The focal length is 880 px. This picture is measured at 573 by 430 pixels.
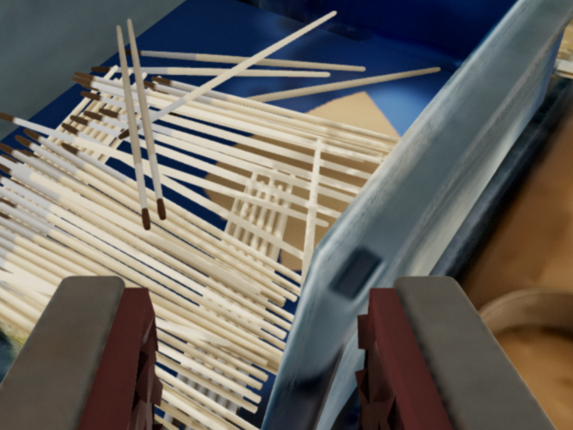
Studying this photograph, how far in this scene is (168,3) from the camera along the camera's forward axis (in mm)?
643

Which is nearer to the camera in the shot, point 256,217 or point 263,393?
point 263,393

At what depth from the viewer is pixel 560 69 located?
60.5cm

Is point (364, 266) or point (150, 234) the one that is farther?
point (150, 234)

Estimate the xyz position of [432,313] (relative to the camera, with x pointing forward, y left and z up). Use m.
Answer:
(0.068, -0.011, -0.007)

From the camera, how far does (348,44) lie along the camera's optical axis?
2.025 feet

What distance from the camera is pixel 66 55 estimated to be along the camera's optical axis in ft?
1.854

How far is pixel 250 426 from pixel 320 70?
298 mm

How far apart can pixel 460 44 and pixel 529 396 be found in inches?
21.64

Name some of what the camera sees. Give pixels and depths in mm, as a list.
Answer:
- thin cream stick (263, 52): 565 mm

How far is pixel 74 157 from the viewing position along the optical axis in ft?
1.573

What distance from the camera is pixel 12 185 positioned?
46.2 cm

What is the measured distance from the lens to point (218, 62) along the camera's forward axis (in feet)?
1.956

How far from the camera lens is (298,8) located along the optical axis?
635 mm

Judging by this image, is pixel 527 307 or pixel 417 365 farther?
pixel 527 307

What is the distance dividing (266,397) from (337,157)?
0.177 m

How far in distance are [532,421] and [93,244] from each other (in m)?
0.396

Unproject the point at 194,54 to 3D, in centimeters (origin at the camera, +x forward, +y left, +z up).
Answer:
(59.5, 6.2, 10.8)
